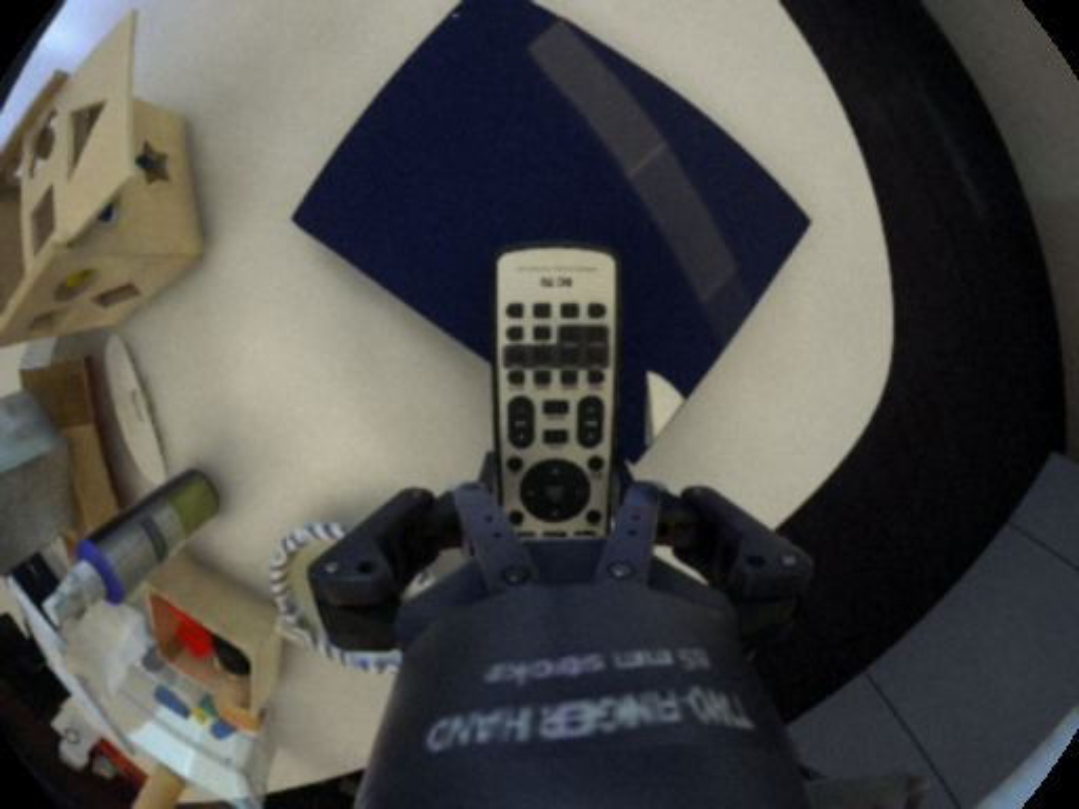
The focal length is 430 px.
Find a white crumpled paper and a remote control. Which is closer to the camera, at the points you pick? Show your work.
White crumpled paper: at (119, 630), depth ≈ 25.0 cm
Remote control: at (574, 357), depth ≈ 16.4 cm
Compare the depths: 16.4 < 25.0
Answer: remote control
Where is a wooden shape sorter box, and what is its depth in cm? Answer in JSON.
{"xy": [159, 239], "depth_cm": 19.6}
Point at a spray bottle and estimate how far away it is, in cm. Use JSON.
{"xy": [161, 515], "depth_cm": 22.4}
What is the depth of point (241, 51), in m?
0.204
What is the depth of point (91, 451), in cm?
24.6
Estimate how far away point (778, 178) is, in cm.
24.0
